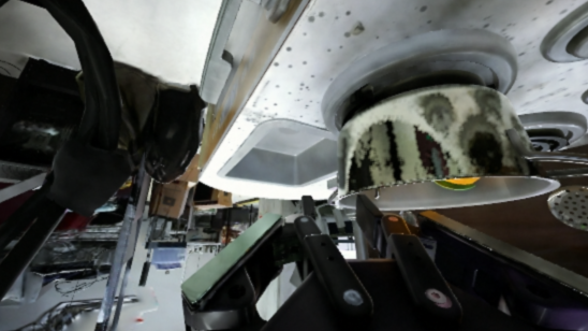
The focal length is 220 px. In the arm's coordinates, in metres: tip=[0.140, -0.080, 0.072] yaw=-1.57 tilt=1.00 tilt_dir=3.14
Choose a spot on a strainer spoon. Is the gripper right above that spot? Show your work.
Strainer spoon: at (561, 205)
Where the gripper would land: (328, 123)
Error right in the image: about 0.255 m
Error up in the image: about -0.067 m
Image right, in the arm's axes = (cos(yaw), sin(yaw)) = (cos(-1.57), sin(-1.57)) = (0.001, -1.000)
Image up, in the arm's axes = (-sin(yaw), cos(yaw)) = (1.000, 0.001)
Move = error right * image right + error up * image up = 0.255 * (0.001, -1.000) + (-0.067) * (1.000, 0.001) = (-0.067, -0.255) m
Goal = tip + move = (0.140, -0.080) + (-0.067, -0.255) = (0.073, -0.335) m
Distance to move = sqrt((-0.067)^2 + (-0.255)^2) = 0.264 m
Lined up (within 0.02 m)? 0.264 >= 0.02, so no
